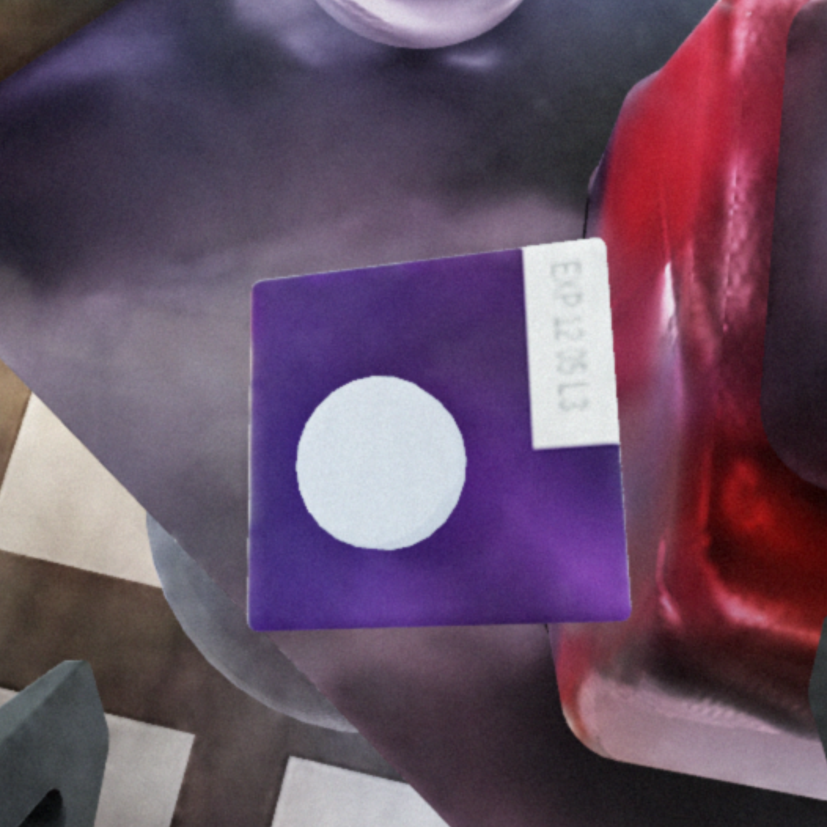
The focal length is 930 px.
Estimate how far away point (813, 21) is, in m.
0.227
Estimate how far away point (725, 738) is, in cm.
24.5
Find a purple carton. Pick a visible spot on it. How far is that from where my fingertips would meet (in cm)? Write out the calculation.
Where the fingertips would meet: pixel (457, 678), depth ≈ 11.5 cm
Purple carton: pixel (496, 343), depth ≈ 18.2 cm
Ahead = object depth − fingertip depth = 18.2 − 11.5 = 6.7 cm
Right of the fingertips ≈ 0.8 cm
Down from the fingertips ≈ -4.7 cm
Straight-line distance = √(ahead² + right² + down²) = √(6.7² + 0.8² + (-4.7)²) = 8.2 cm
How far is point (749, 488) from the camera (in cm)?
21.3
